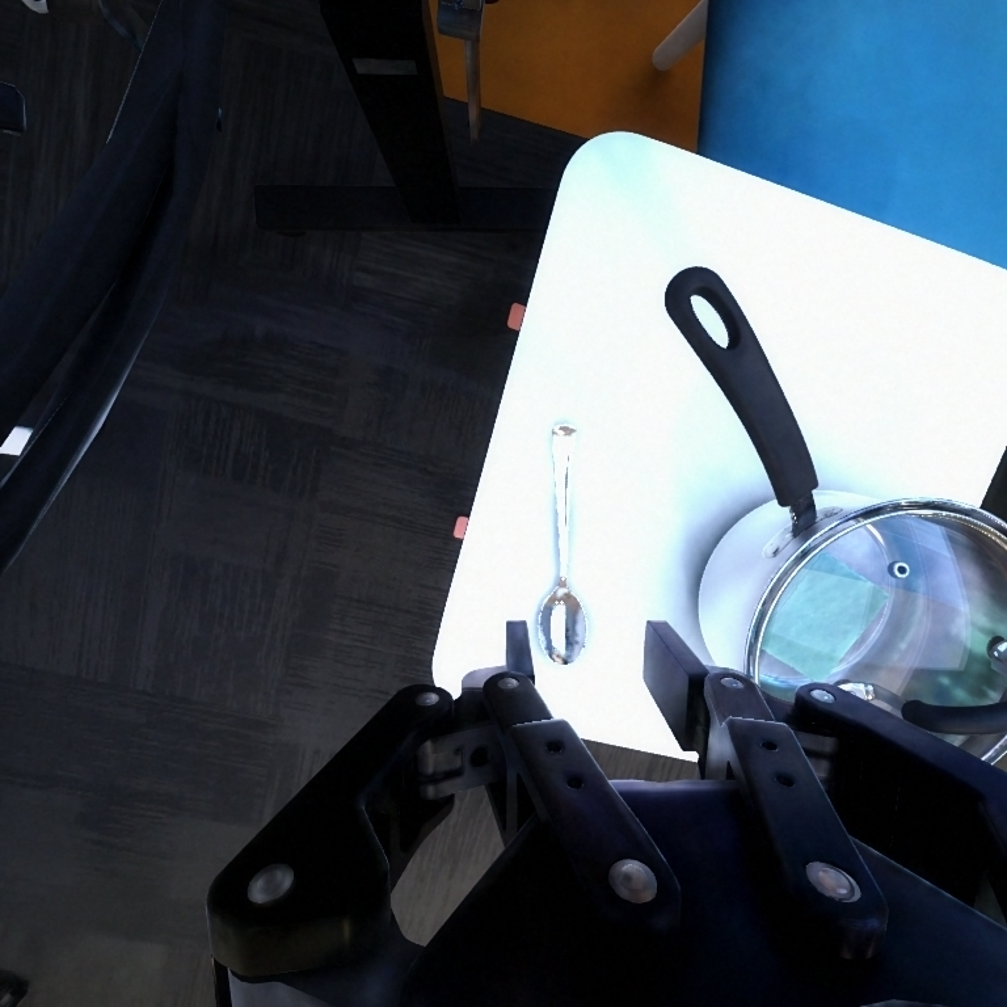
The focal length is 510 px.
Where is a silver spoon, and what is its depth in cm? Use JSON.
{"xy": [560, 643], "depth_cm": 37.1}
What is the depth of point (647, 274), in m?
0.34
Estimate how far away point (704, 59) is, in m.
0.54
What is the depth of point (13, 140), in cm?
86.2
